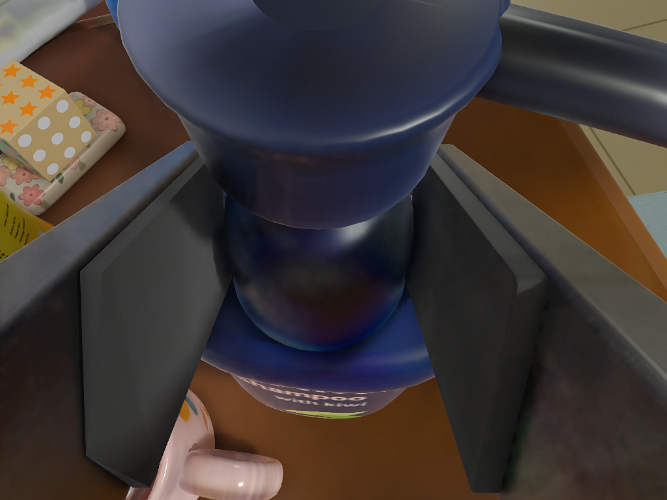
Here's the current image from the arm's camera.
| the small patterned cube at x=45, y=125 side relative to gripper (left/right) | left |
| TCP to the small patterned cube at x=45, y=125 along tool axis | 26.2 centimeters |
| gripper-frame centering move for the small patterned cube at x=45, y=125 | 20.5 centimeters left and 2.8 centimeters down |
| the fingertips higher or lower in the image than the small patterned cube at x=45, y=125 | lower |
